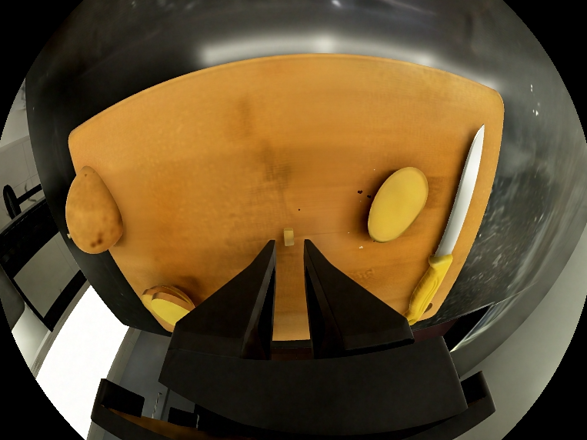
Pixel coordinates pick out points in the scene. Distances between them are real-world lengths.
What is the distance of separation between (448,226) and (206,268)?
0.179 m

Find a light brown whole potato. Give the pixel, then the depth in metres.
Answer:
(93, 235), 0.094 metres

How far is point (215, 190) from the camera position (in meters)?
0.112

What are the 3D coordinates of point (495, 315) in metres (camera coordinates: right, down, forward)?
(0.422, 0.201, 0.258)

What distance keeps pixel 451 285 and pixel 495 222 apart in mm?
80

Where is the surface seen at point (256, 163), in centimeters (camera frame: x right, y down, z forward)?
(-1.9, -3.0, 10.5)

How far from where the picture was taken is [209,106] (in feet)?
0.292

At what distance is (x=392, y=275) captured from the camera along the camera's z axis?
0.492ft

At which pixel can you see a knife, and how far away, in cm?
[425,298], 15.2 cm

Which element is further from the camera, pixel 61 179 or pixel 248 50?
pixel 61 179

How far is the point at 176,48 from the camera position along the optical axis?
3.03 inches

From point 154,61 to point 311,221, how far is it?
0.140 metres

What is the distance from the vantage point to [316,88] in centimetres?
8.6

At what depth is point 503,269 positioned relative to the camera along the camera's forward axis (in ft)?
0.588

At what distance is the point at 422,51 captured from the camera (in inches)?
3.06

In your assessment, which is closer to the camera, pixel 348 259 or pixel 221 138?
pixel 221 138

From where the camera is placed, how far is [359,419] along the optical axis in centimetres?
2.6

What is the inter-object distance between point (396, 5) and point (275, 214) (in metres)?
0.151
